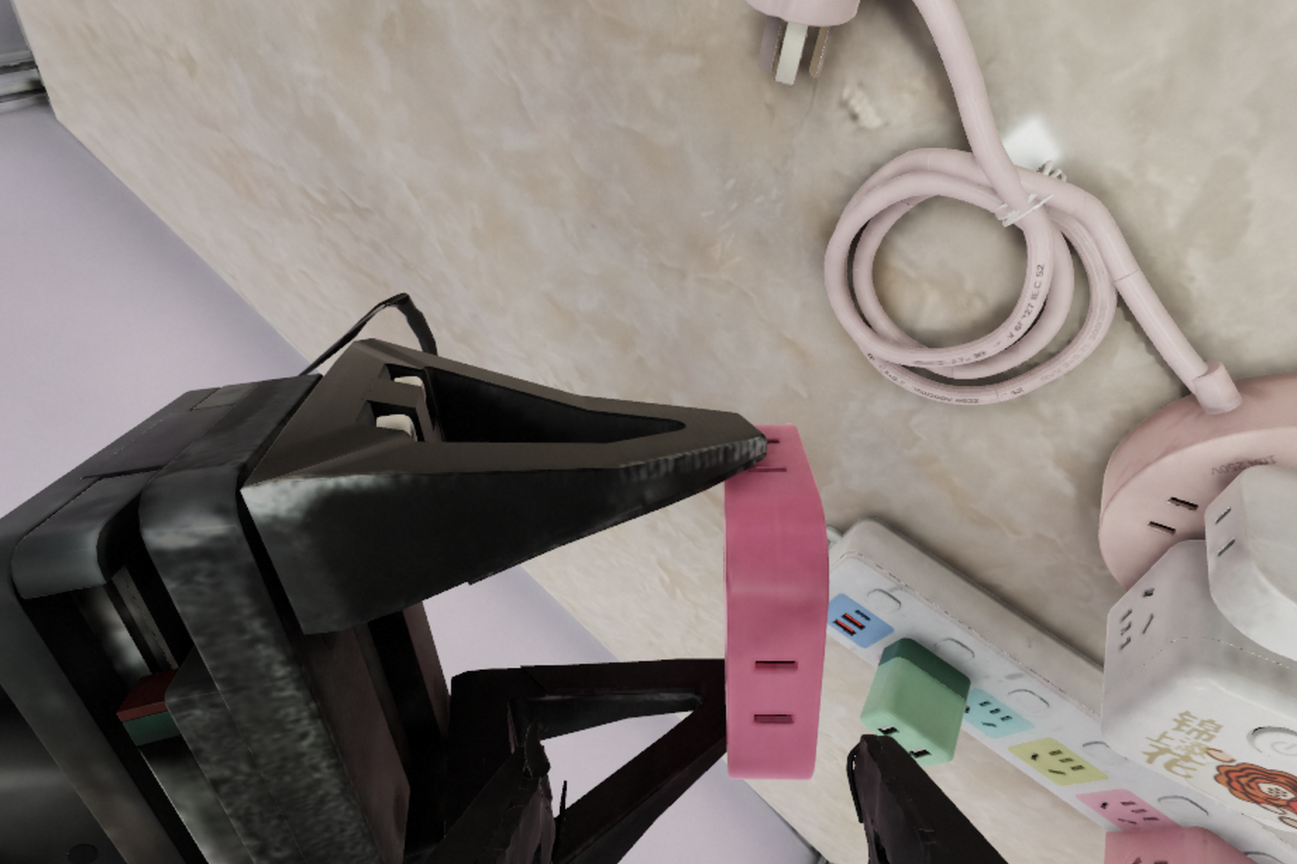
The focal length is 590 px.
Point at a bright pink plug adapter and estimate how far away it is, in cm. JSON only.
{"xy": [767, 608], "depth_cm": 9.4}
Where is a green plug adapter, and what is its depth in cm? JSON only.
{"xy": [926, 712], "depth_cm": 28.4}
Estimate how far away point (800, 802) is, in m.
0.632
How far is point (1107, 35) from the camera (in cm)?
15.7
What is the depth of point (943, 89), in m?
0.182
